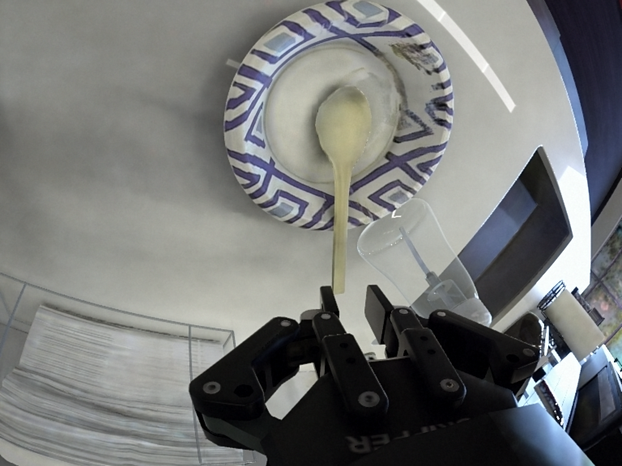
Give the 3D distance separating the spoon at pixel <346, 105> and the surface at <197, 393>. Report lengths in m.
0.180 m.
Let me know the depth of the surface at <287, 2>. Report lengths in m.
0.120 m.
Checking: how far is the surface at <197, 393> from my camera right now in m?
0.068 m.
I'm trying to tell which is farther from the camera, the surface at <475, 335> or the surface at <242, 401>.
The surface at <475, 335>.
